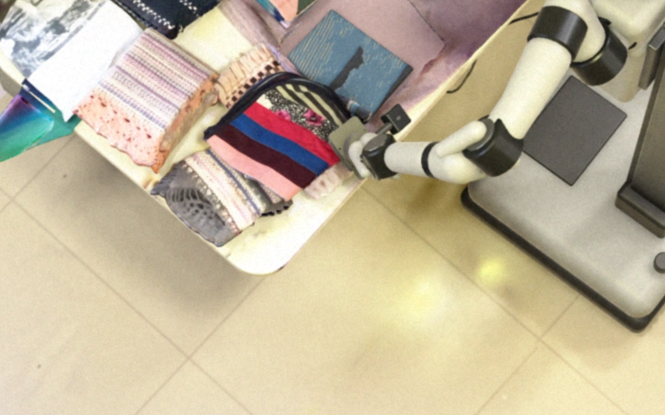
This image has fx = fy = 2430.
Input: Let me know the depth of the multicolour striped pouch seen at 289,131. [cm]
Output: 452 cm
Input: the depth at point 565,321 in cm?
Output: 523 cm
Input: Find the depth of point 191,380. [cm]
Output: 523 cm
Input: Distance, point 321,223 to the multicolour striped pouch seen at 289,131 in cm?
Output: 18 cm
